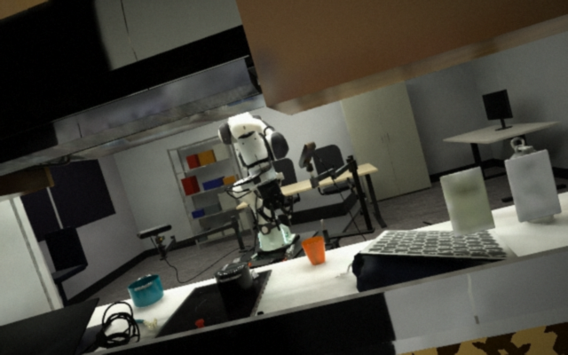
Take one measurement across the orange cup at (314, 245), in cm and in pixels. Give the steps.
Real size ≈ 10.0 cm
Edge pixels: (310, 237), (322, 262)
Size in the image = √((322 − 310)² + (262 − 237)²) = 28 px
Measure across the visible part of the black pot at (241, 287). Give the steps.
Real size ≈ 10.9 cm
Edge pixels: (219, 290), (251, 276)
Size in the image = √((251 − 219)² + (290 − 276)²) = 35 px
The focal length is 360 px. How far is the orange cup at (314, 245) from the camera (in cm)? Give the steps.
Distance from the camera = focal length × real size / size in the image = 360 × 10.0 / 28 = 128.6 cm
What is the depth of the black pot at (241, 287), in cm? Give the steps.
Distance from the camera = focal length × real size / size in the image = 360 × 10.9 / 35 = 112.1 cm
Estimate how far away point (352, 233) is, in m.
1.849
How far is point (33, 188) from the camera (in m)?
1.024
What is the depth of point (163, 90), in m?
0.672
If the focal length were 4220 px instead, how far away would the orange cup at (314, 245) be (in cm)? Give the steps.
Distance from the camera = focal length × real size / size in the image = 4220 × 10.0 / 28 = 1507.1 cm
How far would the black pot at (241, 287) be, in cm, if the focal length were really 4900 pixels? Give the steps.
Distance from the camera = focal length × real size / size in the image = 4900 × 10.9 / 35 = 1526.0 cm
